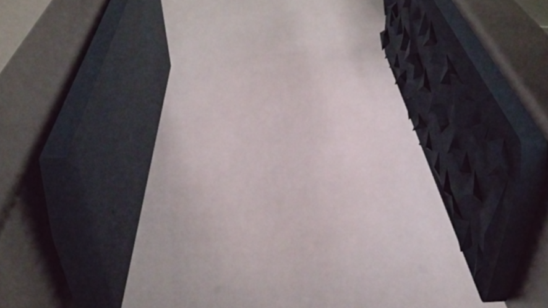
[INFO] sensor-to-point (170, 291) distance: 193 mm
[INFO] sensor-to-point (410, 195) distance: 185 mm
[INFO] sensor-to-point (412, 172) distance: 183 mm
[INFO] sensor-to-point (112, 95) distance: 61 mm
